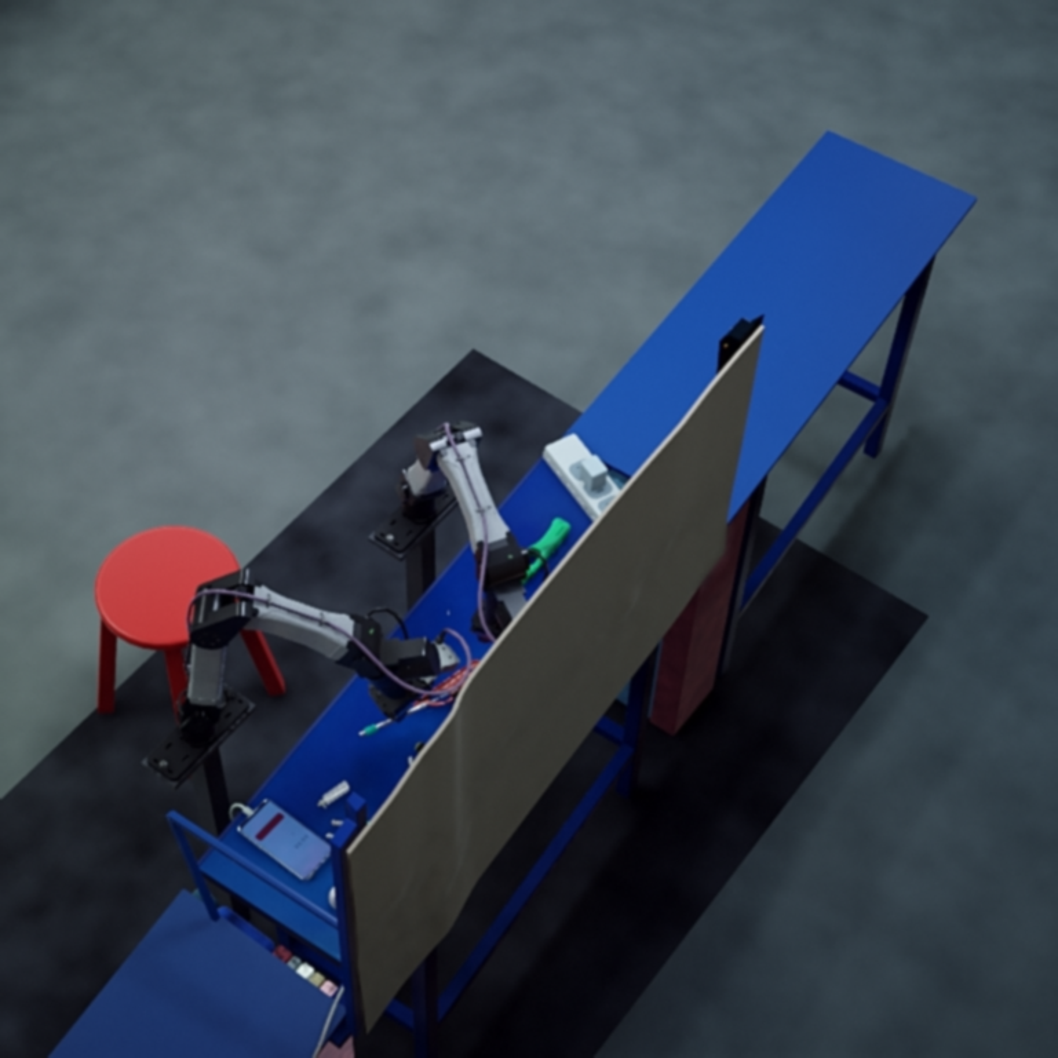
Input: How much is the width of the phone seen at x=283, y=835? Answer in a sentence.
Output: Side to side, the width of the phone seen at x=283, y=835 is about 8 cm.
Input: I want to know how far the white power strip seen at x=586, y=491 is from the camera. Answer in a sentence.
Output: From the viewpoint of this photo, the white power strip seen at x=586, y=491 is 374 cm away.
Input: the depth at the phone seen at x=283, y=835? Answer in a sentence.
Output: Along the camera's viewing axis, the phone seen at x=283, y=835 is 330 cm out.
